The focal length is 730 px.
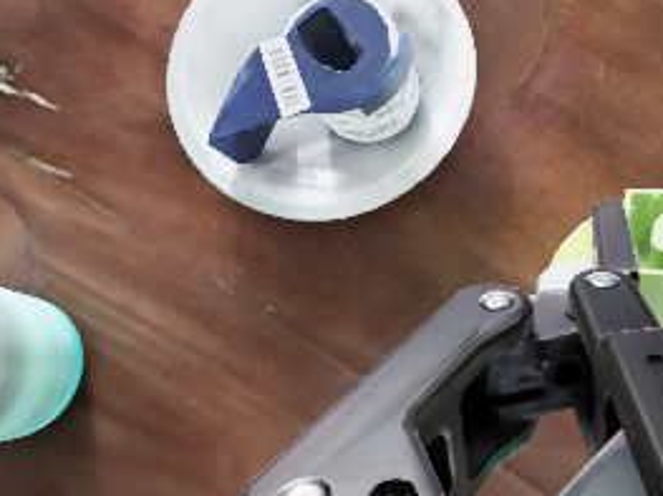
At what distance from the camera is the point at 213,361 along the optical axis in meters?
0.362

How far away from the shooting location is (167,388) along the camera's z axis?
0.366 metres

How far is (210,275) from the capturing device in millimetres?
370

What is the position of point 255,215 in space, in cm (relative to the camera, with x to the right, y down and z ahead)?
(-2.9, -1.6, 36.9)

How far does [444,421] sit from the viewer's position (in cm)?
10.3

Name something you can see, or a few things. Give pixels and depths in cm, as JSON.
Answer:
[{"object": "blue white container", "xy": [336, 31], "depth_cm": 33.4}]

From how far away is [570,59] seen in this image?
33.9cm

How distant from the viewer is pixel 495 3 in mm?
354

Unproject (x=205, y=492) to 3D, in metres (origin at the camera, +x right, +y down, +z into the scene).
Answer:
(-0.048, 0.109, 0.353)

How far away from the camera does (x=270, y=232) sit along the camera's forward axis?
365 millimetres

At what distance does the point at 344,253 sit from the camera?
1.161 feet
